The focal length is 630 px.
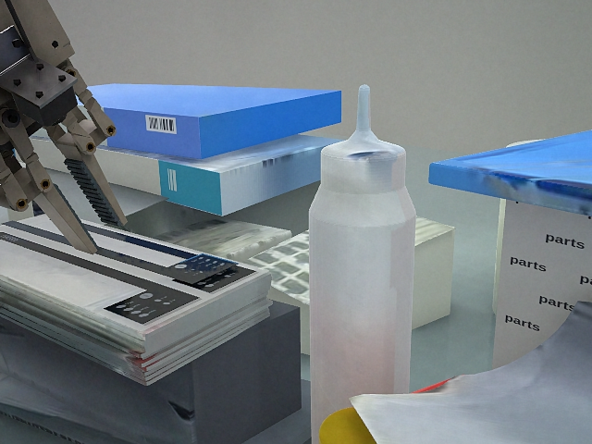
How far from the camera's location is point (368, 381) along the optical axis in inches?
14.23

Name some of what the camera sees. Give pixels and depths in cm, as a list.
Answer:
- blue folder (494,171): 35.6 cm
- white squeeze bottle (348,262): 34.2 cm
- black panel (197,270): 40.0 cm

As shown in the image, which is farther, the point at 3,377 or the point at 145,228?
the point at 145,228

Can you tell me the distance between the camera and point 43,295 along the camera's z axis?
1.247ft

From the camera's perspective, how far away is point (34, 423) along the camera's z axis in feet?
1.475

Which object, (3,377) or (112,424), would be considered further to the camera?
(3,377)

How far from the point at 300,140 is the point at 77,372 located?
340 mm

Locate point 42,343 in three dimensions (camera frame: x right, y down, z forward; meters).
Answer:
(-0.186, 0.089, 0.459)

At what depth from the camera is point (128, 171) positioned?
1.971ft

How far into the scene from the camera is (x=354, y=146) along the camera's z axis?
13.44 inches

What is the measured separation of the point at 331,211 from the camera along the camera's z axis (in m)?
0.342

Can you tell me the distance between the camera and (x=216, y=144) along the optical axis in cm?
57.9

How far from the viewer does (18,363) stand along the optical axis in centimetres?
48.7

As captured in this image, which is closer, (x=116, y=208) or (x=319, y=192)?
(x=319, y=192)

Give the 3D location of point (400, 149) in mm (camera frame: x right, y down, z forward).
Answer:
(58, -40, 347)

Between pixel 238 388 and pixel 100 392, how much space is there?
0.101 m

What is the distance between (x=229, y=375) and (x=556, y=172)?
0.230 m

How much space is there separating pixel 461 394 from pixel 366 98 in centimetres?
16.7
